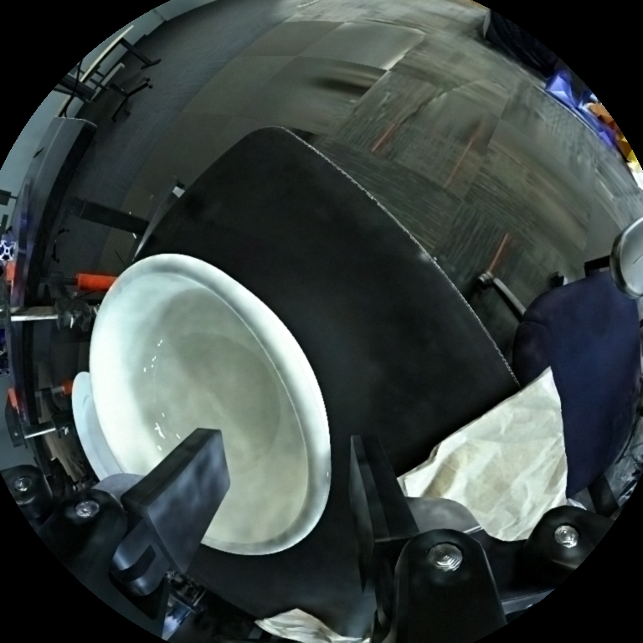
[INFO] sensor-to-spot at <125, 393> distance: 0.10 m
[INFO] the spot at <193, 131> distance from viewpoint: 1.01 m
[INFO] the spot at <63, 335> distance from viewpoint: 0.24 m
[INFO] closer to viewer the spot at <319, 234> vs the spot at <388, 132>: the spot at <319, 234>
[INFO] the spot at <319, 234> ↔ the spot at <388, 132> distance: 1.02 m
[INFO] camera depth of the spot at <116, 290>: 0.08 m
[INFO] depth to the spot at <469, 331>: 0.11 m
